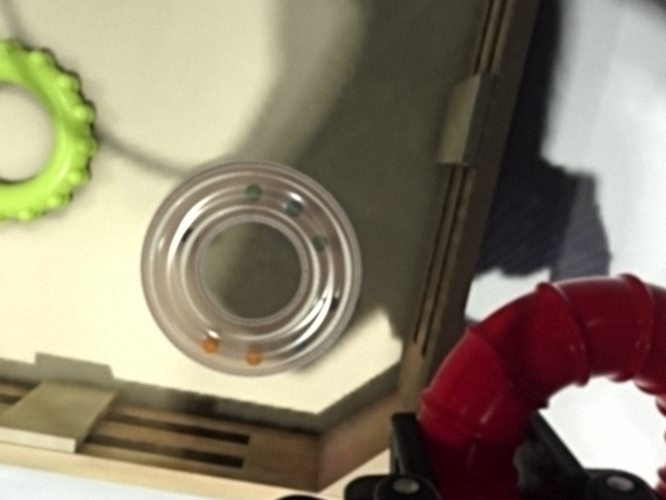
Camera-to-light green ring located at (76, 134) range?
23.6 centimeters
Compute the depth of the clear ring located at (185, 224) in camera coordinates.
23.0 centimeters
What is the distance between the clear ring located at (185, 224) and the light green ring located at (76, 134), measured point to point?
5.4 centimeters
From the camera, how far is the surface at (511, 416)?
14.0 centimeters
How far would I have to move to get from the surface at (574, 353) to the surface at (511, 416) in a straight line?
2.0 centimeters
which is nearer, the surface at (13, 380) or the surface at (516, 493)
the surface at (516, 493)
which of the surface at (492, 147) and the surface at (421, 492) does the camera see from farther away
the surface at (492, 147)
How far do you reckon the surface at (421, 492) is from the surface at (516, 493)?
5.2 centimeters
